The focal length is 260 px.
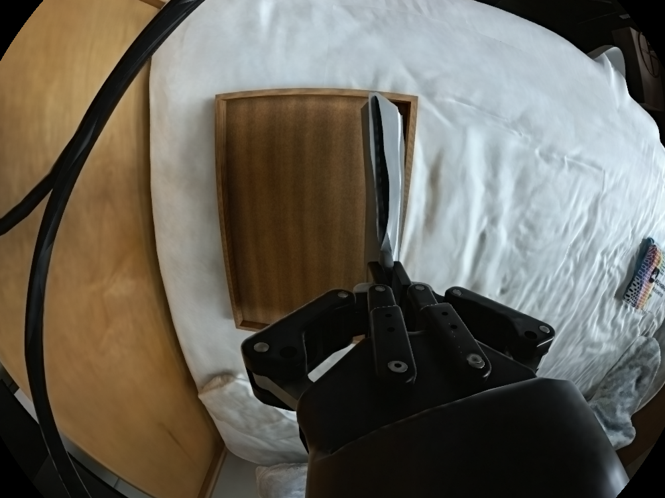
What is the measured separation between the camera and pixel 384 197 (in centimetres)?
16.1

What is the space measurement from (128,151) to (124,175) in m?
0.043

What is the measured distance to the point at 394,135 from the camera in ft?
0.598

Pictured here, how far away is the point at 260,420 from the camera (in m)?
0.565

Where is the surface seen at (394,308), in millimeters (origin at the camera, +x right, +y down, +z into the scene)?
(24, 23, 98)

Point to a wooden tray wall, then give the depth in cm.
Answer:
(276,93), 26.8 cm

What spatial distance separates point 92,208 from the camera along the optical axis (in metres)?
0.280

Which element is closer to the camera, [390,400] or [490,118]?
[390,400]

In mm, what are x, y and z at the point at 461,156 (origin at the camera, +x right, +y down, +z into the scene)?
(171, -122, 301)

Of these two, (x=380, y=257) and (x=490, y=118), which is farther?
(x=490, y=118)

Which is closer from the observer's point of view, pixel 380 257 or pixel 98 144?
pixel 380 257

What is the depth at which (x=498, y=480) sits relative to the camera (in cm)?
2.0

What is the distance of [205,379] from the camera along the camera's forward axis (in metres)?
0.551

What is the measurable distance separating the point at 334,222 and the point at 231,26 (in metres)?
0.319

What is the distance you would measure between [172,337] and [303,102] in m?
0.613

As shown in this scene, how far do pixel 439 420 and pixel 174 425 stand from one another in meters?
0.838

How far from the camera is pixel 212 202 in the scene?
0.356 metres

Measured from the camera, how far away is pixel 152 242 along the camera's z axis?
45.3 cm
